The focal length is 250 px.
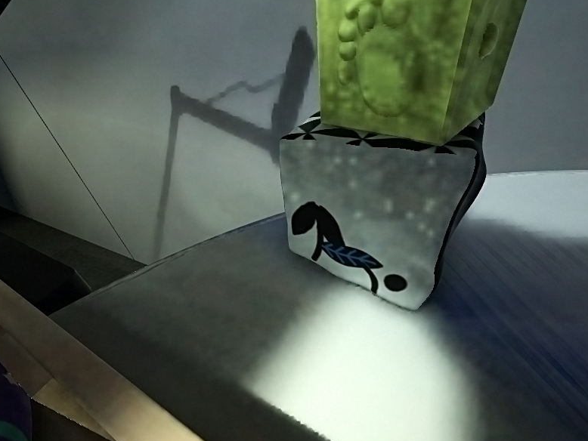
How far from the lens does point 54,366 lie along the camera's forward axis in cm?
6.8

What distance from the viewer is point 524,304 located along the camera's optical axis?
0.129m

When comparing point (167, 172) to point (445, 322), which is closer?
point (445, 322)

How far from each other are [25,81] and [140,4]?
866 millimetres

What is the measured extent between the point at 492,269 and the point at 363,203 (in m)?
0.093

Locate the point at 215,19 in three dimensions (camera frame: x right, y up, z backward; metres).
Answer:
(-0.181, 0.462, -0.542)

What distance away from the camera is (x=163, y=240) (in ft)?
4.403

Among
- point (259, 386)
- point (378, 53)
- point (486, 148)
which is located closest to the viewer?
point (378, 53)

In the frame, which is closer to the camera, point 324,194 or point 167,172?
point 324,194

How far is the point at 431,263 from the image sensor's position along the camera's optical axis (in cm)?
11.0

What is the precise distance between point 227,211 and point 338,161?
88.8 cm

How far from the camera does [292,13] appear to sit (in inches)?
18.92

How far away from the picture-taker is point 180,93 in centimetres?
70.6

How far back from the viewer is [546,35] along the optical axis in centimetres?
37.9

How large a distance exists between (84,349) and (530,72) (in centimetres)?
61.6

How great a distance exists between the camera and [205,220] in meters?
1.050

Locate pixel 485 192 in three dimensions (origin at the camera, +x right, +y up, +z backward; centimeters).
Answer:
(14.7, 2.3, -20.1)
